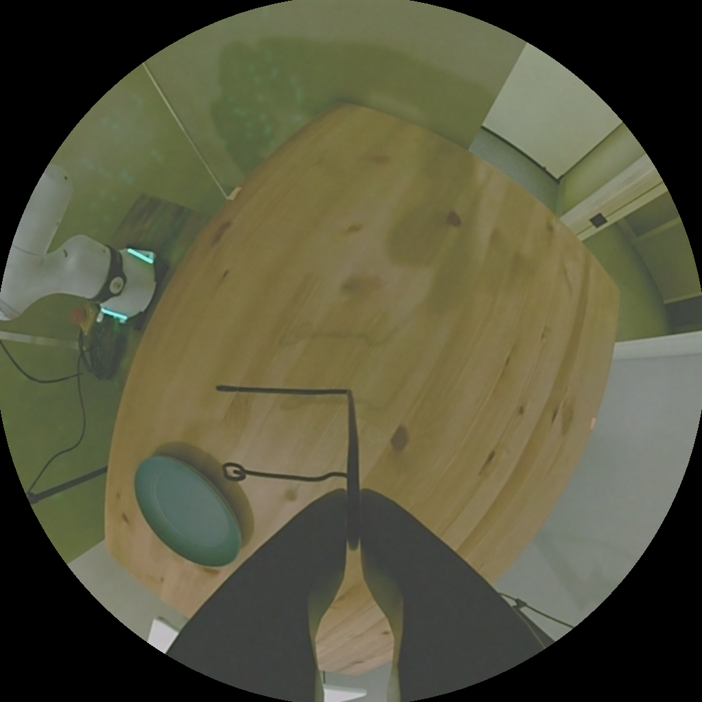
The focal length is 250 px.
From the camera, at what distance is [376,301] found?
284mm

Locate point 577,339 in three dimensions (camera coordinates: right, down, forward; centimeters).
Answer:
(38.3, -1.9, 28.9)

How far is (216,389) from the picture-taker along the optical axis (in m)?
0.17

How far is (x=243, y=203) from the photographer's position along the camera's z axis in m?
0.29

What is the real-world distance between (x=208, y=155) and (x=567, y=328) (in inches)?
48.89

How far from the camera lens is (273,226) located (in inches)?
11.36

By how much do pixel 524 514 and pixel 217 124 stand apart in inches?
48.79

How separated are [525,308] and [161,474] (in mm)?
590

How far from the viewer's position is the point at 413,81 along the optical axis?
230 mm

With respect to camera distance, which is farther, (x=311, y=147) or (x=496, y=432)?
(x=311, y=147)

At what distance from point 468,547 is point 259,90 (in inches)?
40.27

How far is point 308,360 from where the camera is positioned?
27.8cm

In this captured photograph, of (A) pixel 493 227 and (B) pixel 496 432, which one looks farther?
(A) pixel 493 227

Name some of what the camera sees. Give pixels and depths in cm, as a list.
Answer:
- black wire rack (352, 443): 9.0 cm

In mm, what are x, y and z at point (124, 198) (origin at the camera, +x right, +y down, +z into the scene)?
(-783, -527, 464)

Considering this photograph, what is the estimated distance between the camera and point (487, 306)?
0.29 metres

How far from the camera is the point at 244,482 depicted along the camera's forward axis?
26.5 centimetres

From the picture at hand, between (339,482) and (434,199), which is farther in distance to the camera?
(434,199)
